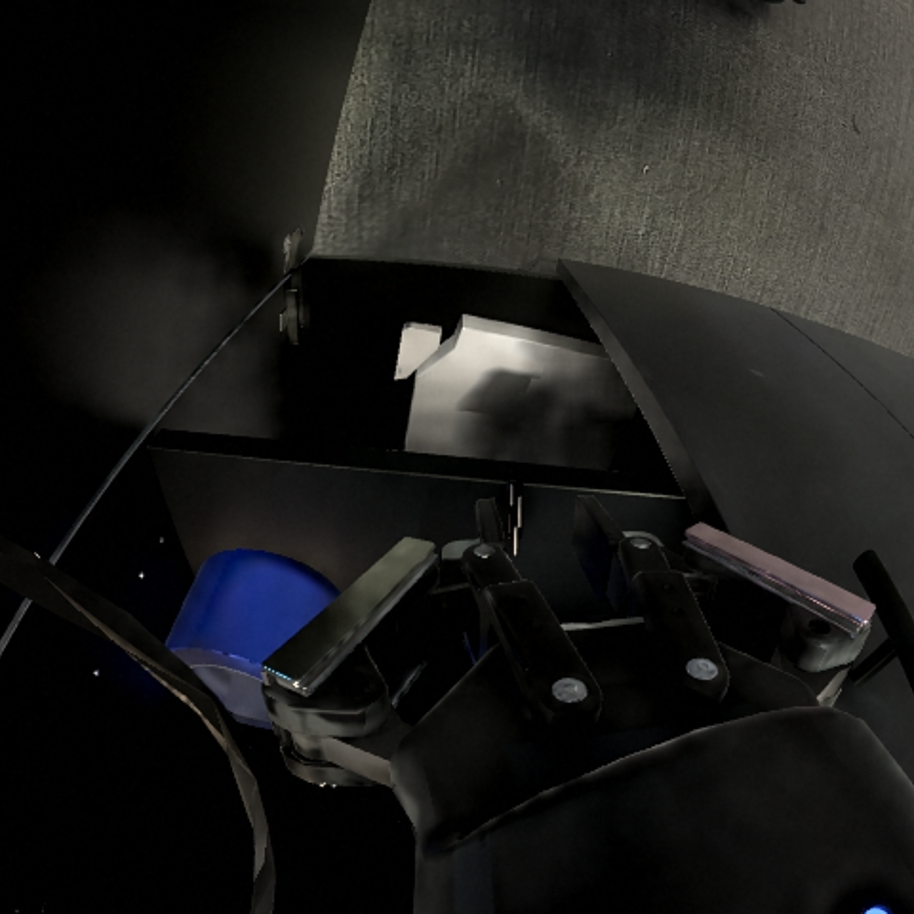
Must the jaws be moved left so they line up with pixel (852, 429)? Answer yes or no.
no
If the gripper were to line up with pixel (709, 393), would it shift left or right?
right
How far must you still advance to be level with pixel (852, 429)?
119 millimetres
What's the approach distance from the fingertips to pixel (709, 393)?
131 millimetres
Is pixel (802, 537) leftwards compared to the claw? Answer yes or no.
no
Along the gripper's pointing direction, how far is the fingertip plane from pixel (802, 537)?
7 millimetres
